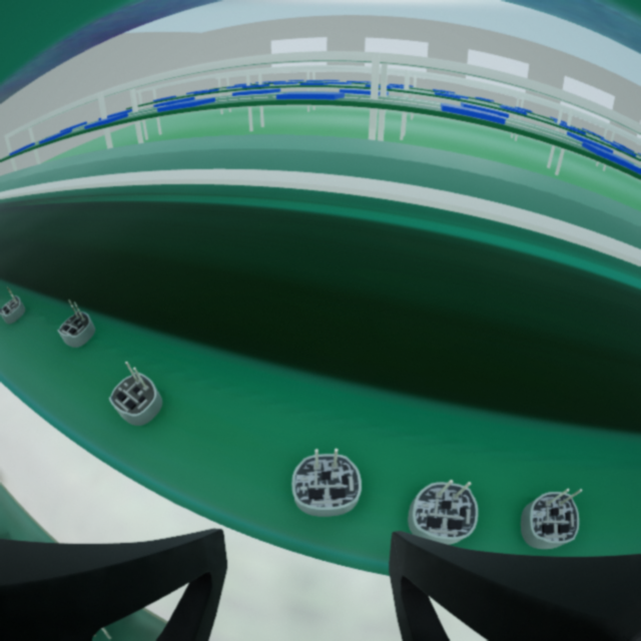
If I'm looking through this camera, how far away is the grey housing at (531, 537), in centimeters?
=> Somewhere near 10.2 cm.
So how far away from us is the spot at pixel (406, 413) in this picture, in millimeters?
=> Looks like 163 mm.
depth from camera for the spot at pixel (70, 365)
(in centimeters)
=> The spot at pixel (70, 365) sits about 18.2 cm away.
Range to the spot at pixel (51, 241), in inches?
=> I'd estimate 13.0 in.
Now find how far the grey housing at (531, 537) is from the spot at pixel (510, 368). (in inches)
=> I get 4.2 in.
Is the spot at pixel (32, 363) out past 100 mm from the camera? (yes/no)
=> yes
